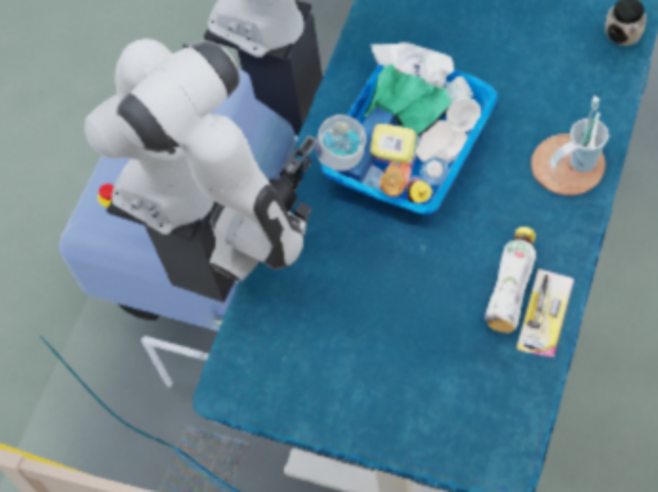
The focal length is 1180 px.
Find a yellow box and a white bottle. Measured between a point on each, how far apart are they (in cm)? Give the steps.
Yellow box: at (390, 147), depth ≈ 252.5 cm
White bottle: at (521, 256), depth ≈ 241.8 cm
Difference across the image ≈ 35.8 cm
Depth difference = 252.5 − 241.8 = 10.7 cm
Straight-line distance = √(difference across the image² + depth difference²) = √(35.8² + 10.7²) = 37.4 cm
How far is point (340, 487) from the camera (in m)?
3.09
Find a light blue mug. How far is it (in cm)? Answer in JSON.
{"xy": [578, 163], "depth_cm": 253.7}
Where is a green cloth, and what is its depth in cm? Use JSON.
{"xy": [403, 90], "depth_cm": 258.9}
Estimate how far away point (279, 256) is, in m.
2.25
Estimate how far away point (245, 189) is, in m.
2.08
